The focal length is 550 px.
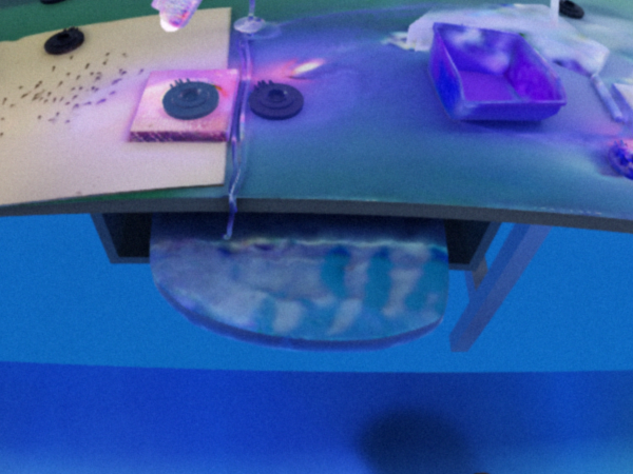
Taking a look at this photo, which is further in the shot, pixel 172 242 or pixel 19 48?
pixel 19 48

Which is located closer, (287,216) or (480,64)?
(287,216)

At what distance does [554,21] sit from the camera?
0.640 meters

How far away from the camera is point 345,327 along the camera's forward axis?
1.477 ft

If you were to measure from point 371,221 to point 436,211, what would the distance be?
0.211 ft

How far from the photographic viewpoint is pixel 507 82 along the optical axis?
592mm

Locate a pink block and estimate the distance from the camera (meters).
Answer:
(226, 81), 0.528 meters

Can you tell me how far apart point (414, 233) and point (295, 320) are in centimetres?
15.0

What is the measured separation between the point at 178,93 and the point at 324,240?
197 millimetres

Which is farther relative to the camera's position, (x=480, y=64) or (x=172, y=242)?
(x=480, y=64)

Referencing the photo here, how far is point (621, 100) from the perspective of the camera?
22.85 inches

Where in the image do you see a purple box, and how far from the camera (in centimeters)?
(461,61), 58.5 centimeters

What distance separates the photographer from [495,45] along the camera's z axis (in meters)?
0.568

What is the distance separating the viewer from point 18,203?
0.439m

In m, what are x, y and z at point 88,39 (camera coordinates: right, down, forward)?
(-0.269, -0.250, 0.599)

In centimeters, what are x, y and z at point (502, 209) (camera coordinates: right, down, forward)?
(17.3, -2.9, 48.9)

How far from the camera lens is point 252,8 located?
584 mm

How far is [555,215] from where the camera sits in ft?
1.624

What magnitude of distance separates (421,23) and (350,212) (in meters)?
0.270
